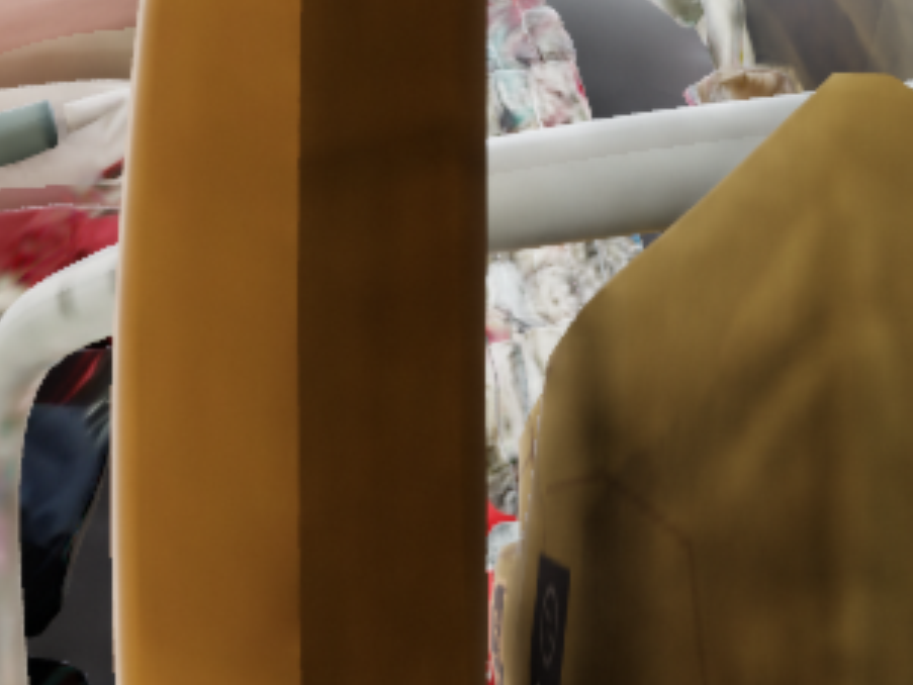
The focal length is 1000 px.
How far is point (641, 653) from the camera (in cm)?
15.6
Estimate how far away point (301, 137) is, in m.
0.053
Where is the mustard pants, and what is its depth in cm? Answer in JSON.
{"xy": [262, 316], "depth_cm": 5.2}
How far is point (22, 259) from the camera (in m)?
1.237
